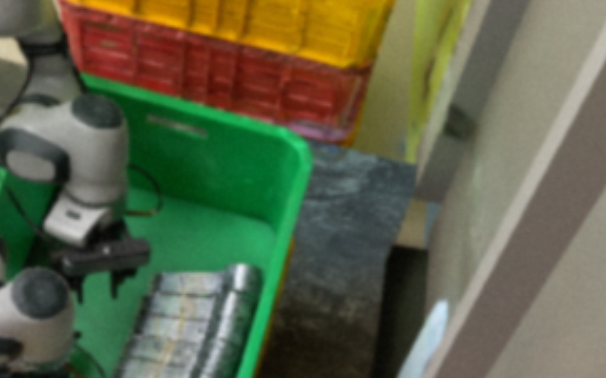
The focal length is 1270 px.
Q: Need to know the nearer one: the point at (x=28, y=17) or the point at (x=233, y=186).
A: the point at (x=28, y=17)
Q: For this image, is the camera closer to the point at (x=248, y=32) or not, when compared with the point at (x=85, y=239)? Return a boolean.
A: false
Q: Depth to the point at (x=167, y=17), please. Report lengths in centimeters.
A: 243 centimetres
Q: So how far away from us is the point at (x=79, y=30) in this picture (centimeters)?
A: 249 centimetres
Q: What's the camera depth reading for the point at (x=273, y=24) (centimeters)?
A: 239 centimetres
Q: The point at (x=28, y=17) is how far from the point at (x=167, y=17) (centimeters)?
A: 85 centimetres
